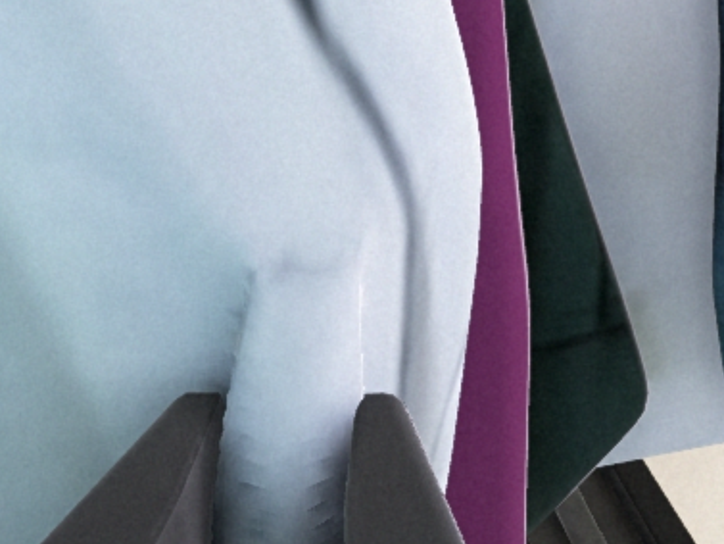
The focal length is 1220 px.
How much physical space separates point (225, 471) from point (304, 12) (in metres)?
0.037

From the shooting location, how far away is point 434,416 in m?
0.119

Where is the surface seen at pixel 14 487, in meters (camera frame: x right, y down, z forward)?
(-0.029, 0.018, 0.105)

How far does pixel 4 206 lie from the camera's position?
0.315 ft

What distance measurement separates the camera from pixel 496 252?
0.201m

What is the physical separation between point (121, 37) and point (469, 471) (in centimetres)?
13.9

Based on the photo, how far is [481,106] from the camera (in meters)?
0.189

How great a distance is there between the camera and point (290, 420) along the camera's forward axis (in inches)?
3.21

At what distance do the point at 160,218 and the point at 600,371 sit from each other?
0.195m

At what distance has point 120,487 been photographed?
7.5 centimetres

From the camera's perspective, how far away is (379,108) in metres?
0.098

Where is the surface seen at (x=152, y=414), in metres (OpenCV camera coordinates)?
(-0.016, 0.011, 0.096)

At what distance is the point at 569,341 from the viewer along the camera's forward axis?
266mm

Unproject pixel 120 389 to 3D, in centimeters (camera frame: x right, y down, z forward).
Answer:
(-1.9, 0.9, 9.7)

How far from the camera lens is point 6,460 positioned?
10.5 centimetres

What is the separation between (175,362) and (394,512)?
2.8cm
